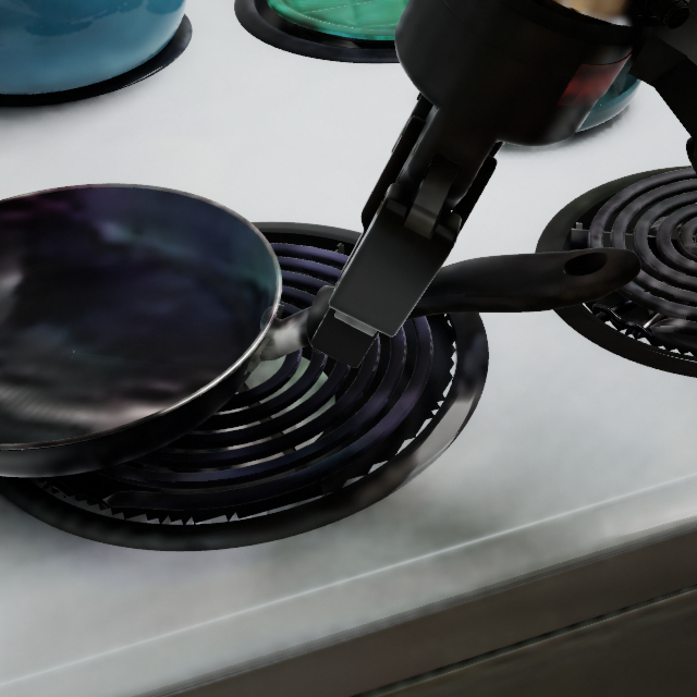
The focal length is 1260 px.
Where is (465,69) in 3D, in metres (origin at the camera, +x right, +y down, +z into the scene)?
(0.038, -0.090, 0.408)

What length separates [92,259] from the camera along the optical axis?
66.1cm

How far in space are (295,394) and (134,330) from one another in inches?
3.71

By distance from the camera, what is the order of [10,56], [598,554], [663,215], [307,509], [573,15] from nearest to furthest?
[573,15]
[598,554]
[307,509]
[663,215]
[10,56]

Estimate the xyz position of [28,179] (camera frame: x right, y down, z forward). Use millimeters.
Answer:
(-193, -102, 760)

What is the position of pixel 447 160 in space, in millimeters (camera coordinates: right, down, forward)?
(34, -64, 431)

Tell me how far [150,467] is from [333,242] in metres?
0.167

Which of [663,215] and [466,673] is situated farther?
[663,215]

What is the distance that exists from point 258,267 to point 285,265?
48 millimetres

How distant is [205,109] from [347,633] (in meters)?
0.448

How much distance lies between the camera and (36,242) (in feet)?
2.166

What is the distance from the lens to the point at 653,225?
689mm

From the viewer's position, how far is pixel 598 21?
399 mm

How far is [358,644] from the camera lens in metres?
0.467

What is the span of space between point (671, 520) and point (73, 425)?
258 millimetres

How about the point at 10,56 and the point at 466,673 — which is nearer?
the point at 466,673

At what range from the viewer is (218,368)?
582 mm

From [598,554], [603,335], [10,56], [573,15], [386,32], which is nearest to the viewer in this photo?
[573,15]

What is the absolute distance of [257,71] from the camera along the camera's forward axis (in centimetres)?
85.7

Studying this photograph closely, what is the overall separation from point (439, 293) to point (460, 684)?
0.508ft

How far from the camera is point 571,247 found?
669 mm

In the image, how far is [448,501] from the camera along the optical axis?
51.8cm

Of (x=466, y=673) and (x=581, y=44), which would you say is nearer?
(x=581, y=44)
